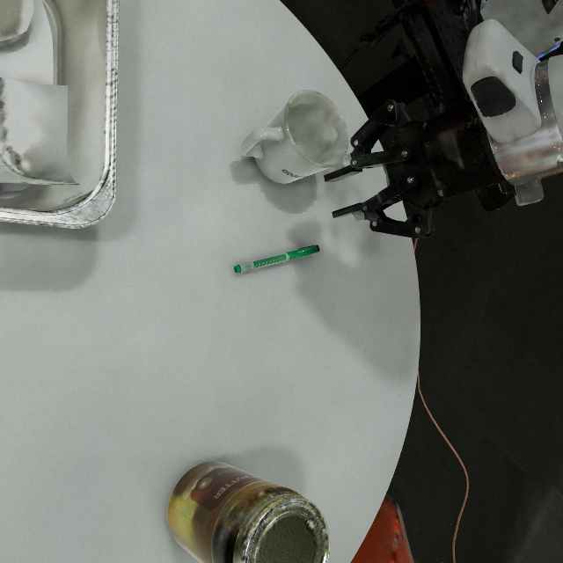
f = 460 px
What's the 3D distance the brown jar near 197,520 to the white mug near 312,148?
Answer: 448 mm
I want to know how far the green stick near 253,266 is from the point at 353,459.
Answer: 289 mm
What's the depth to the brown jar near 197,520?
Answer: 400 mm
